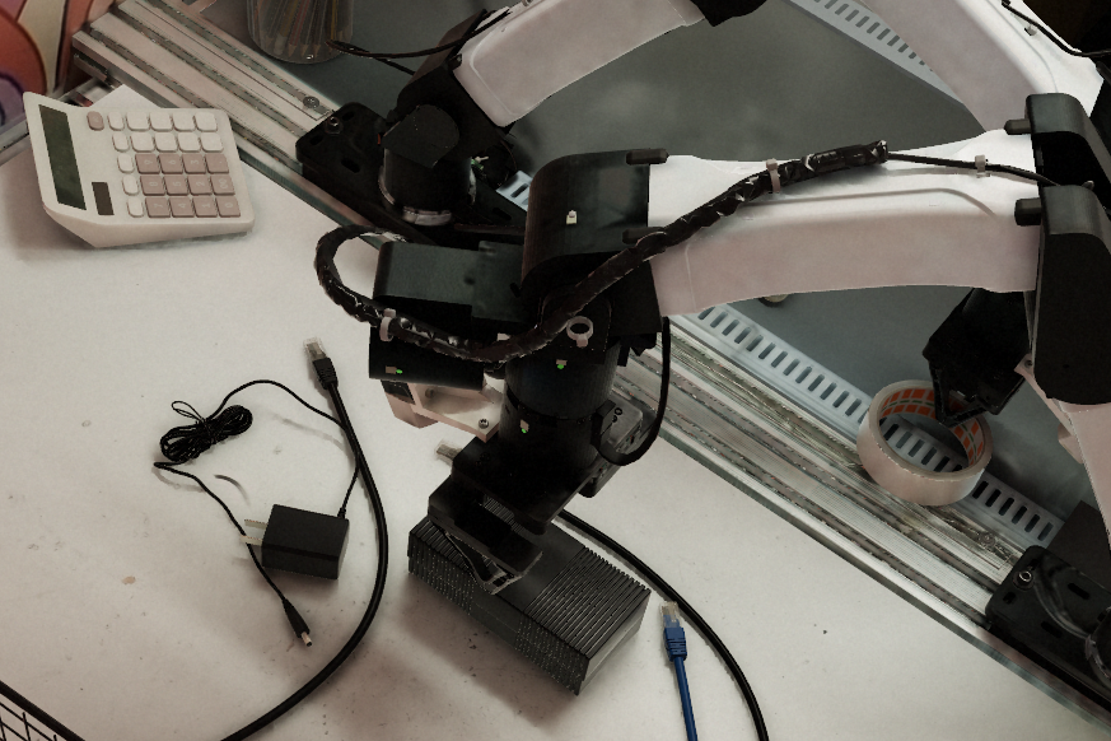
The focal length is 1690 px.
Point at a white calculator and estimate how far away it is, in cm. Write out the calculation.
Position in the image: (150, 182)
Edge pixels: (36, 172), (237, 150)
Apparent span = √((237 − 36)² + (172 − 150)²) = 202 px
Physical span ≈ 14.8 cm
Depth = focal length × physical span ÷ apparent span = 1690 × 14.8 ÷ 202 = 123.8 cm
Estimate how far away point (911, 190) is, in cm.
77.2
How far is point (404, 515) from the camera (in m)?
1.115
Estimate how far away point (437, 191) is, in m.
1.207
